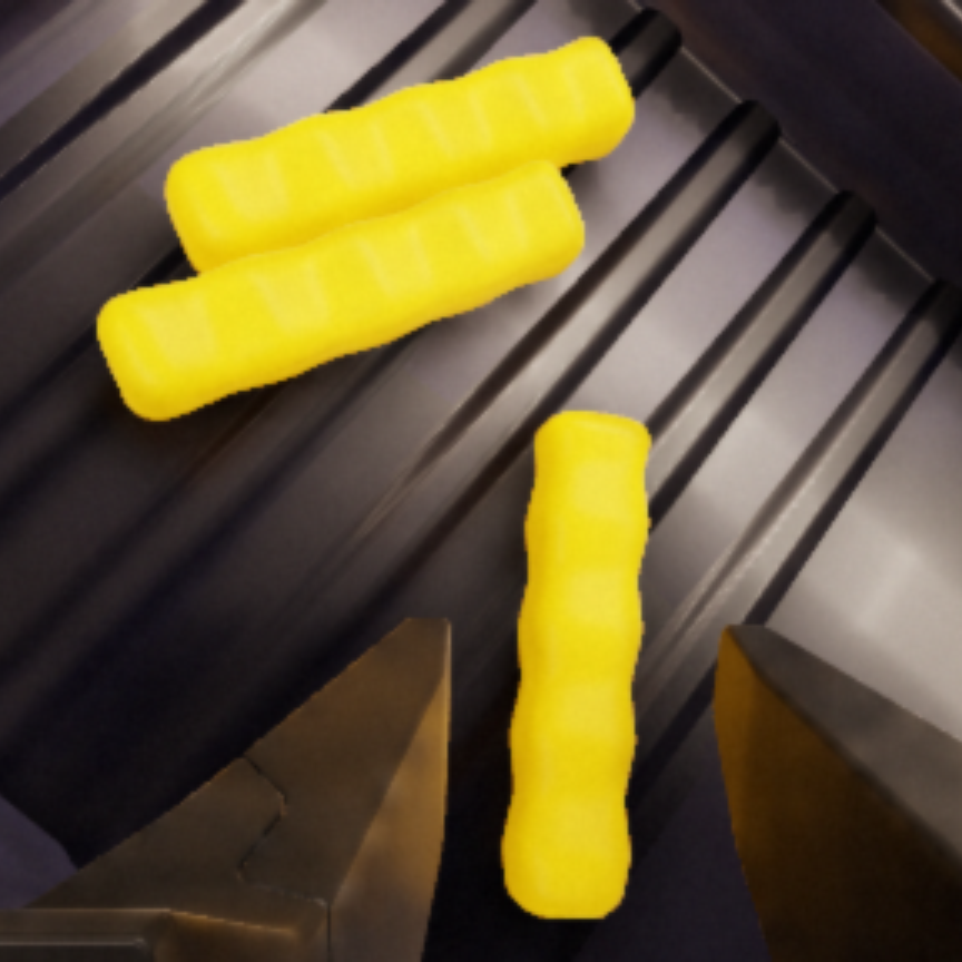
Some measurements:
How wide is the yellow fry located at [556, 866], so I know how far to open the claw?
The yellow fry located at [556, 866]: about 12mm.
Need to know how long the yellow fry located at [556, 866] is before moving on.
52mm.
